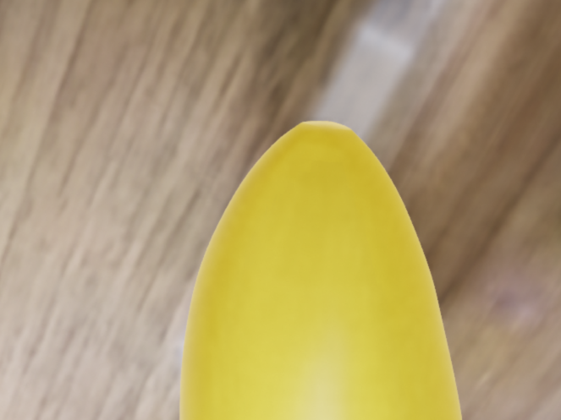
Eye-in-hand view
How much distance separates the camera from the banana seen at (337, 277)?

About 2.9 inches from the camera.

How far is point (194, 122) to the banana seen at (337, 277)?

It's about 2.9 inches.

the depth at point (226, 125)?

Close to 5.6 inches.

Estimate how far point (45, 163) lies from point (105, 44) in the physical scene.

I'd say 1.0 inches.

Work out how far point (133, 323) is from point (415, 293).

3.5 inches

